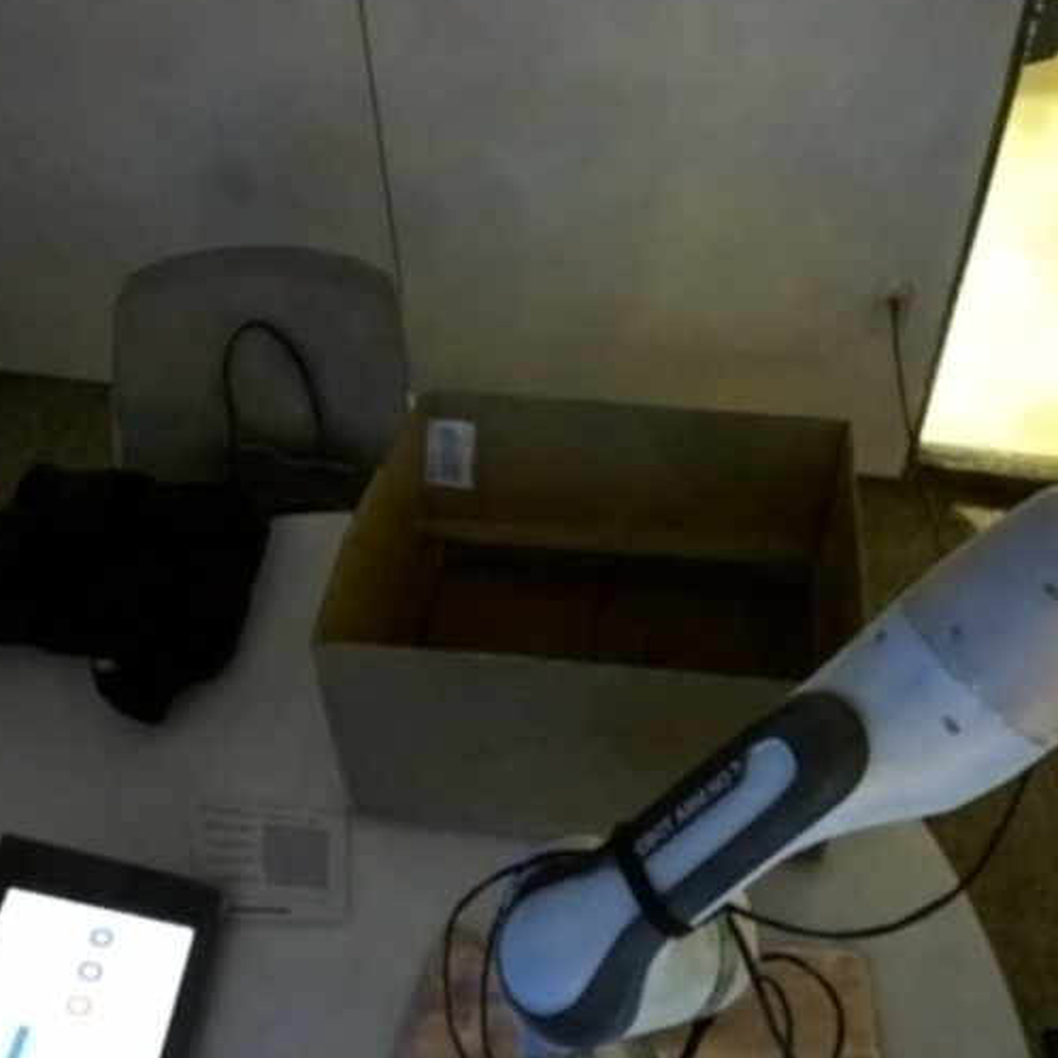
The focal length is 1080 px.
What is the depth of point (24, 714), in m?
1.171
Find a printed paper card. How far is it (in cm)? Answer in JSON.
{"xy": [292, 854], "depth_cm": 104.5}
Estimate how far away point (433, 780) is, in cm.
100.5
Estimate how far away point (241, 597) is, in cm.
122.5
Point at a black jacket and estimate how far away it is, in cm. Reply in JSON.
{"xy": [101, 580], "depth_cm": 110.2}
